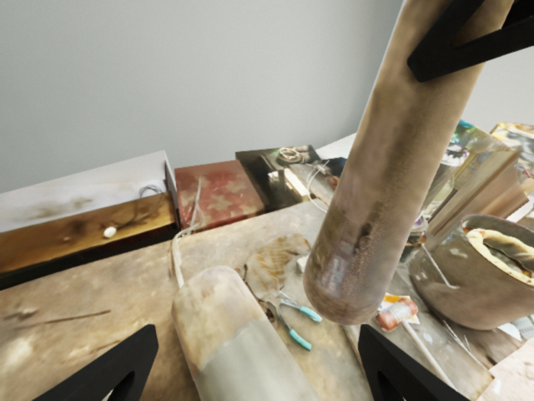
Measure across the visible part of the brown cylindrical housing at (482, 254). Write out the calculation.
Actual span ≈ 24.9 cm
Edges: (468, 327), (490, 214)
Span in pixels = √((490 - 468)² + (327 - 214)²) = 115 px
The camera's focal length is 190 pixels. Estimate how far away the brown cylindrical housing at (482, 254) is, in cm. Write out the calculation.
Depth = focal length · actual span / span in pixels = 190 · 24.9 / 115 = 41.1 cm
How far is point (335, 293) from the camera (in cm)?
21.6
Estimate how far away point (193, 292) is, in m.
0.310
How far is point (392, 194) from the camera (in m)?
0.139
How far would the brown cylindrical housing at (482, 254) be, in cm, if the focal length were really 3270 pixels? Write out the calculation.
Depth = focal length · actual span / span in pixels = 3270 · 24.9 / 115 = 708.0 cm
